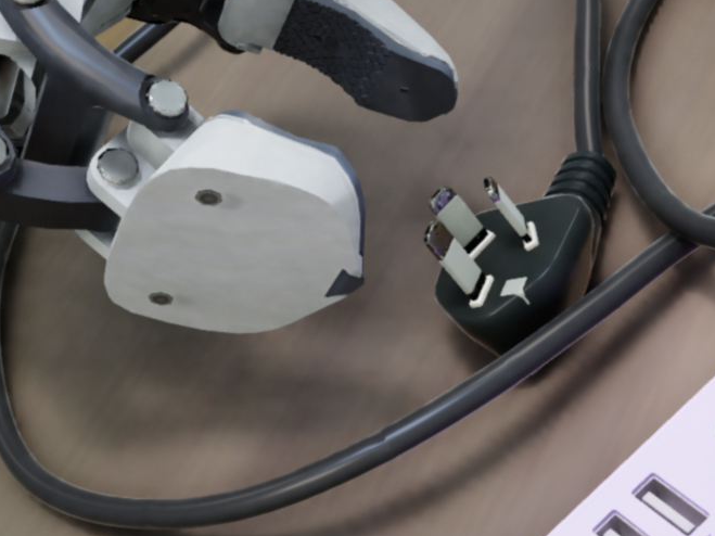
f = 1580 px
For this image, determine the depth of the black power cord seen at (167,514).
32 centimeters
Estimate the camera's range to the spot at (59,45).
29 centimeters
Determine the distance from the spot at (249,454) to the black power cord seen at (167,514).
3 centimeters
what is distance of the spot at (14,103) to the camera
32 centimeters
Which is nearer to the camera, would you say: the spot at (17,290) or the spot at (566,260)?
the spot at (566,260)
